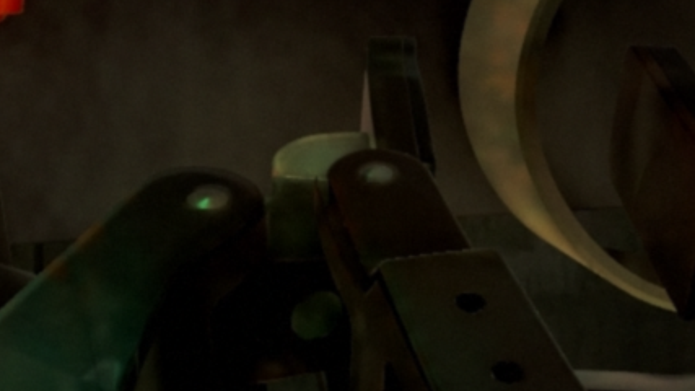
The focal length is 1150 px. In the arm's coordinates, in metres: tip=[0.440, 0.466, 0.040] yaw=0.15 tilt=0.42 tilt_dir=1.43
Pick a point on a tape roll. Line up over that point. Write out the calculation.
Tape roll: at (495, 131)
Where the gripper would land: (471, 94)
Error right in the image ≈ 0.002 m
Error up in the image ≈ -0.005 m
Image right, in the arm's axes = (cos(yaw), sin(yaw)) = (cos(0.15), sin(0.15)) = (0.989, 0.149)
Image up, in the arm's axes = (-sin(yaw), cos(yaw)) = (-0.149, 0.989)
Move = error right × image right + error up × image up = 0.002 × (0.989, 0.149) + (-0.005) × (-0.149, 0.989) = (0.003, -0.005) m
Target = tip + move = (0.440, 0.466) + (0.003, -0.005) = (0.443, 0.461) m
Distance to move = √(0.003² + (-0.005)²) = 0.006 m
Lined up already (within 0.02 m)? 0.006 < 0.02, so yes
